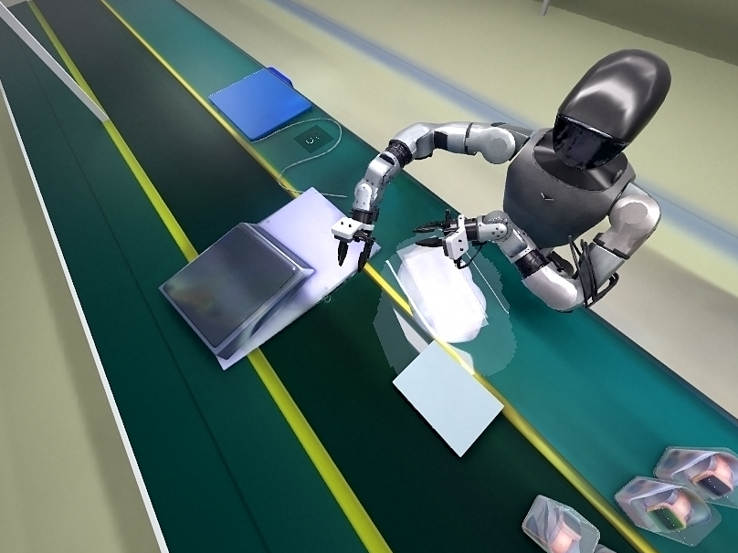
the translucent plastic bag @ (437, 288) z-depth - 79.4 centimeters
farther from viewpoint the white board @ (289, 227) vs the spot at (483, 471) - the white board @ (289, 227)
distance the blue slab @ (255, 109) to the white box @ (470, 402) - 131.3 centimeters
depth of the white box @ (470, 402) - 66.5 centimeters
the blue slab @ (255, 109) camera range - 126.2 centimeters
the spot at (626, 271) farther than the spot at (396, 163) by - 89.0 centimeters
